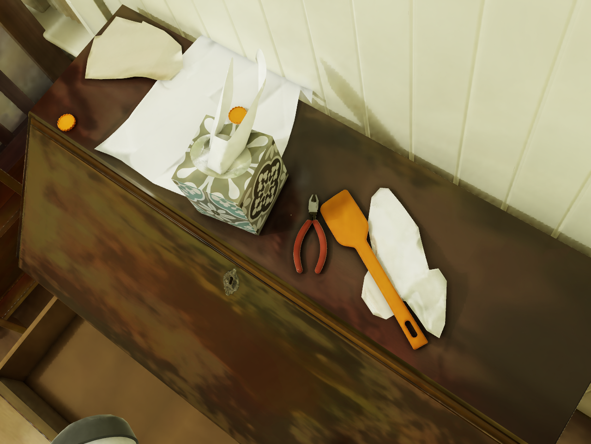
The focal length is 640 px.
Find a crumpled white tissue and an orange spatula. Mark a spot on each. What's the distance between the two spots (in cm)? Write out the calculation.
Crumpled white tissue: pixel (384, 215), depth ≈ 96.7 cm
Orange spatula: pixel (350, 229), depth ≈ 96.1 cm
Difference in the image plane ≈ 5.7 cm
Depth difference = 96.7 - 96.1 = 0.6 cm
Total distance = √(difference in the image plane² + depth difference²) = √(5.7² + 0.6²) = 5.7 cm
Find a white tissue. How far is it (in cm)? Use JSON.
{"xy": [218, 157], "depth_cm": 87.4}
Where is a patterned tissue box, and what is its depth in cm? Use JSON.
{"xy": [258, 190], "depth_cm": 91.7}
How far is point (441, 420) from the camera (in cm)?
87.3
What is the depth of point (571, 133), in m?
0.725
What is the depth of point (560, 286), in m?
0.891
